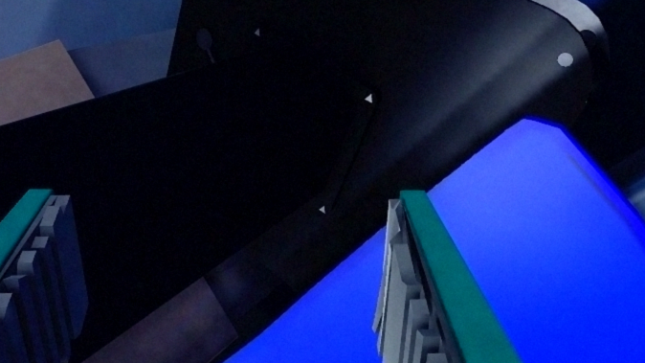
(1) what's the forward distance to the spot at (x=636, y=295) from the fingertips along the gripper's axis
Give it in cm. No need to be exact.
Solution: 4 centimeters
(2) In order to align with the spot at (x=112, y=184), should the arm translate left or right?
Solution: left
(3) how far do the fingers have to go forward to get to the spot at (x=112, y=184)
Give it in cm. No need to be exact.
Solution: 26 centimeters
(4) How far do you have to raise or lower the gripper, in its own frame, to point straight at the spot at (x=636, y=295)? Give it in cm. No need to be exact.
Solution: 5 centimeters down
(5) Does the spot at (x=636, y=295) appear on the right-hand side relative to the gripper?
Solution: yep
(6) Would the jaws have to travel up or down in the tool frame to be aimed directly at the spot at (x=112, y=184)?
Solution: down
